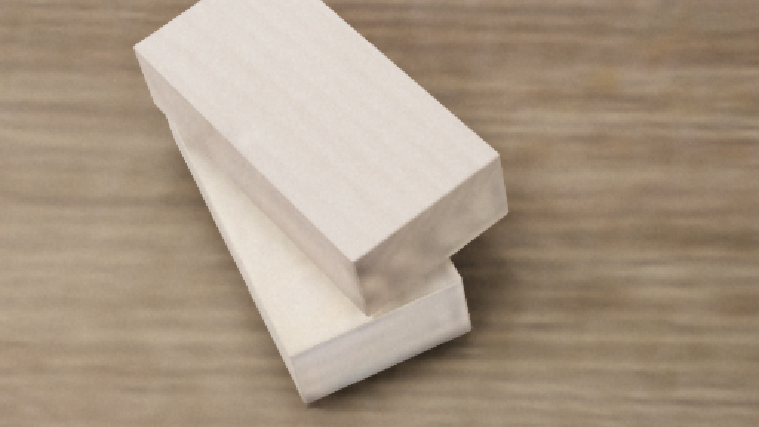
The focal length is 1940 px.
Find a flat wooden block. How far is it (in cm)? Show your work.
Pixel: (285, 64)
Edge pixels: (250, 200), (389, 60)
Size in pixels = √((389 - 250)² + (200 - 60)²) = 197 px
Real size ≈ 3.1 cm
Distance = focal length × real size / size in pixels = 1940 × 3.1 / 197 = 30.5 cm
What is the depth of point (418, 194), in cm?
28.7
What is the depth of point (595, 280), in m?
0.306
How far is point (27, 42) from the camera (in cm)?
36.8
